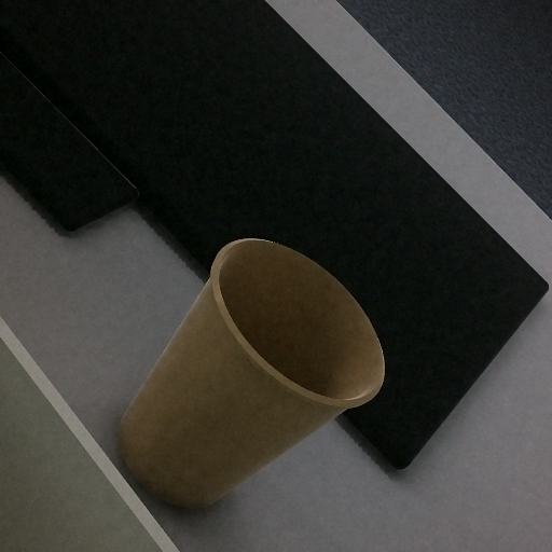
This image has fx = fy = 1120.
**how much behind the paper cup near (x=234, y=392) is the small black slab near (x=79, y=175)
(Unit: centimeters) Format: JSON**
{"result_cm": 14.1}

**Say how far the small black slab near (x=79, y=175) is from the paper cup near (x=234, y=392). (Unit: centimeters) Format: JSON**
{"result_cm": 18.4}

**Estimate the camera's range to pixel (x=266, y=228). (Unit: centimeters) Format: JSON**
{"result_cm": 59.3}

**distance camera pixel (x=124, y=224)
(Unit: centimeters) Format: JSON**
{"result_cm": 54.2}

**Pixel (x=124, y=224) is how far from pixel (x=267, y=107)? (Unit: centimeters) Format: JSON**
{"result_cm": 18.0}

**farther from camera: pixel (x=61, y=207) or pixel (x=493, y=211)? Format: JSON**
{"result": "pixel (x=493, y=211)"}

